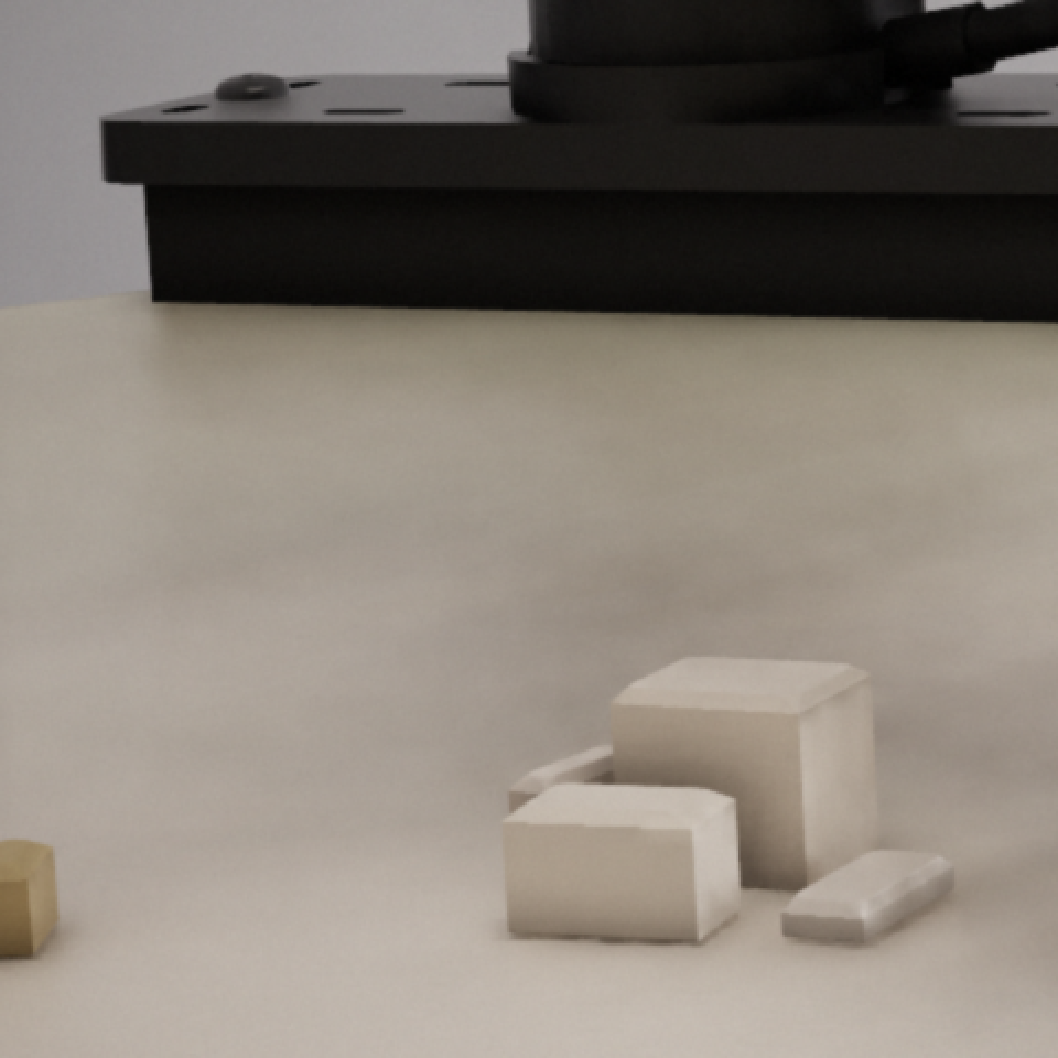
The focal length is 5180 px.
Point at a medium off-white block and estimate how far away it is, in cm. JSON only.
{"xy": [662, 889], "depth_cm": 43.3}
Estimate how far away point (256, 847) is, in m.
0.474
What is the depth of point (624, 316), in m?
0.792
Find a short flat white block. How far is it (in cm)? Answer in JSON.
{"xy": [911, 884], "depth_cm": 43.8}
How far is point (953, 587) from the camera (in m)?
0.576
